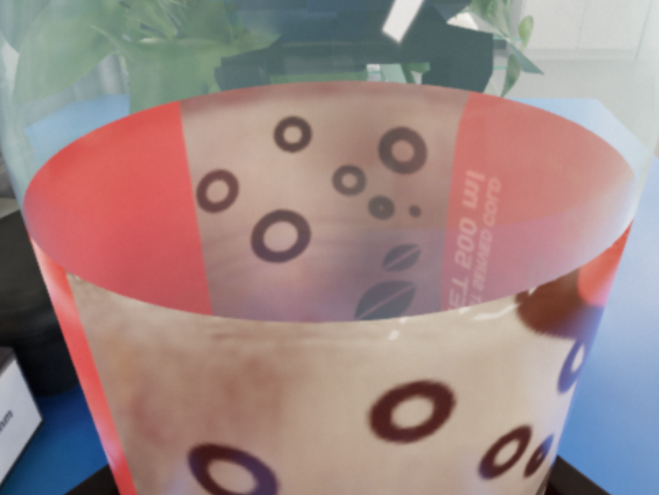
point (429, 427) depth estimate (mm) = 41
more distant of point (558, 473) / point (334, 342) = point (558, 473)
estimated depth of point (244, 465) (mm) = 43
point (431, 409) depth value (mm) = 40
